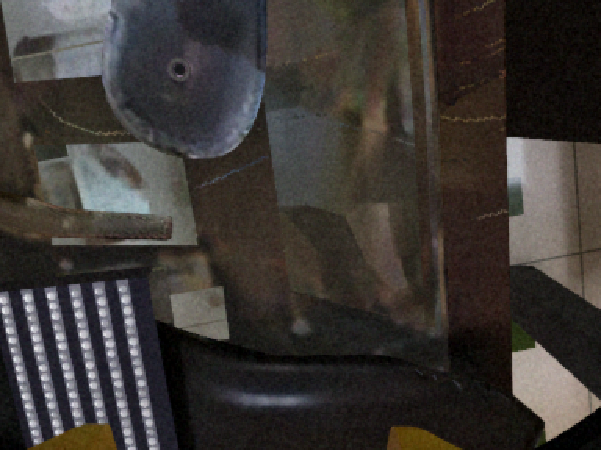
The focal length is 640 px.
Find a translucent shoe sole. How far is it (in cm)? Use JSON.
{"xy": [174, 91], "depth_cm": 21.9}
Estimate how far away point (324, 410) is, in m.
0.237
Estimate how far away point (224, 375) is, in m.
0.240
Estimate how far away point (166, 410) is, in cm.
23.8
